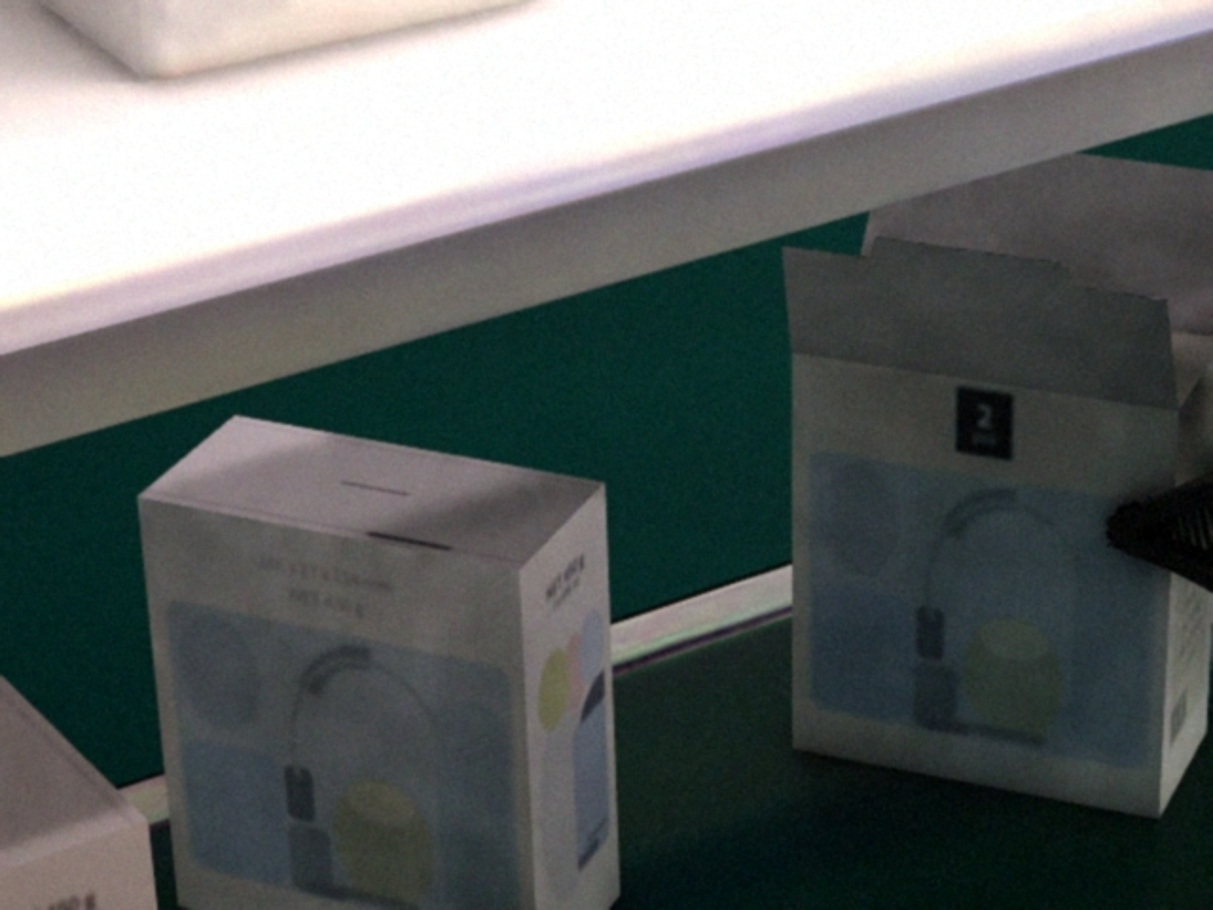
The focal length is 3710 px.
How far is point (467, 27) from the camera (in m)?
1.44
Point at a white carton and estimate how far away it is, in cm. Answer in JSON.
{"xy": [446, 728], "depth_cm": 161.3}
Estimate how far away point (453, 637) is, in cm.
158.9
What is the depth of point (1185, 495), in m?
1.67
